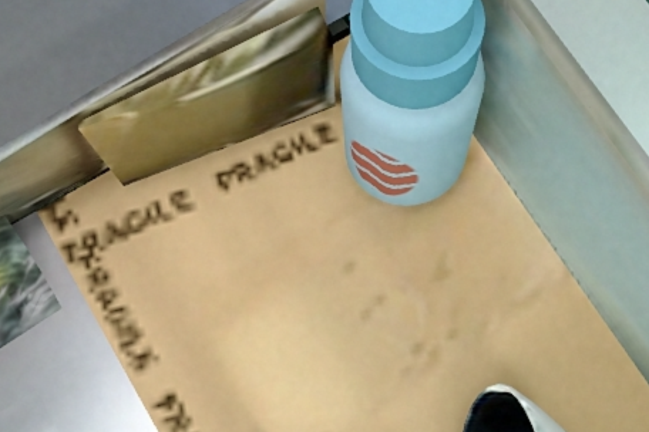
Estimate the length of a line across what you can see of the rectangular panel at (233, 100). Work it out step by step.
Physical size ≈ 13.2 cm
Edges: (105, 163), (332, 53)
Apparent size = sqrt((332 - 105)^2 + (163 - 53)^2) = 252 px
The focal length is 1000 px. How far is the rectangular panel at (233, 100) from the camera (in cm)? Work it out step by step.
Distance from the camera = focal length * physical size / apparent size = 1000 * 13.2 / 252 = 52.4 cm
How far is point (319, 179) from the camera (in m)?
0.573
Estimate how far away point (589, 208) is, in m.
0.486
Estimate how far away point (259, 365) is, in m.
0.535
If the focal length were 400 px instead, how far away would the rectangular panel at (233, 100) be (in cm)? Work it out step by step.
Distance from the camera = focal length * physical size / apparent size = 400 * 13.2 / 252 = 21.0 cm
